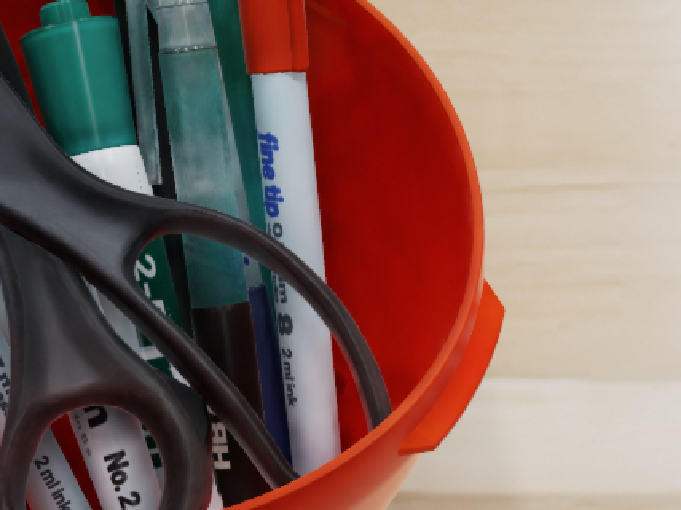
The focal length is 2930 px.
Report the point-to-point distance between point (246, 278) and the marker at (273, 98). Measure in centimetres. No need to be exact. -> 3 centimetres.
Camera distance of the scissors at (43, 255) (centimetres)? No need to be exact. -> 51 centimetres.
Along the viewing direction, how far away is point (255, 7) (centimetres)? No need to be exact. -> 53 centimetres.
Estimate how far point (324, 185) lies from the translucent writing utensil at (177, 37) in the physical scene. Measure in centimetres. No need to be exact. -> 6 centimetres.
Looking at this photo, what's the depth of point (246, 278) (centimetres)? No need to be exact. -> 54 centimetres.
